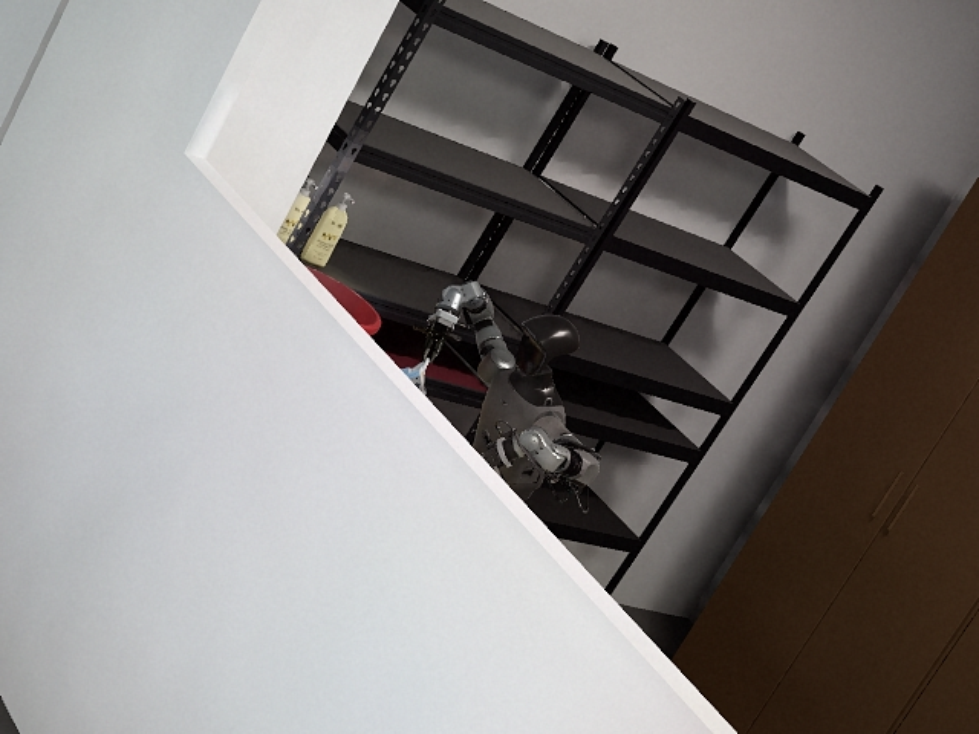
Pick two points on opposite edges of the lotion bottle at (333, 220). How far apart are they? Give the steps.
Real size ~ 20.6 cm
Opposite edges: (310, 264), (347, 194)
Apparent size = sqrt((347 - 310)**2 + (264 - 194)**2) = 79 px
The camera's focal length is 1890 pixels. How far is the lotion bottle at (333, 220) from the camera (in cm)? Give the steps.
Distance = focal length * real size / apparent size = 1890 * 20.6 / 79 = 492.8 cm
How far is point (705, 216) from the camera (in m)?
6.013
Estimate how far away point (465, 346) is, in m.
5.665
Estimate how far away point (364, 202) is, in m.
5.352
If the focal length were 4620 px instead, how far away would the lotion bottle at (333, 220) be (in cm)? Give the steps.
Distance = focal length * real size / apparent size = 4620 * 20.6 / 79 = 1204.7 cm
